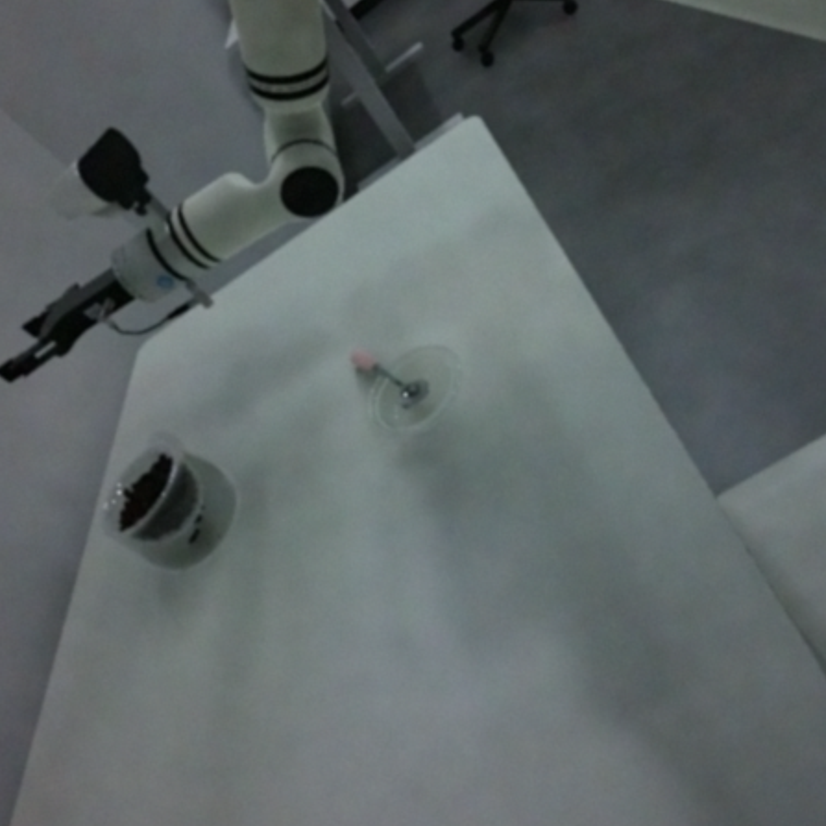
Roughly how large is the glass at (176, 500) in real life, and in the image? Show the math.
Real span ≈ 10.0 cm
Opposite edges: (138, 558), (205, 458)
Span in pixels = √((205 - 138)² + (558 - 458)²) = 120 px
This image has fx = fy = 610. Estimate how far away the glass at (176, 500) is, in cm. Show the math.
Distance from the camera = focal length × real span / span in pixels = 610 × 10.0 / 120 = 50.8 cm
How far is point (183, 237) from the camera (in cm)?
50.5
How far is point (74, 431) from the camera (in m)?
0.783
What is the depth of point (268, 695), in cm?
43.2
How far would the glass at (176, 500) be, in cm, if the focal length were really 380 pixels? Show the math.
Distance from the camera = focal length × real span / span in pixels = 380 × 10.0 / 120 = 31.7 cm
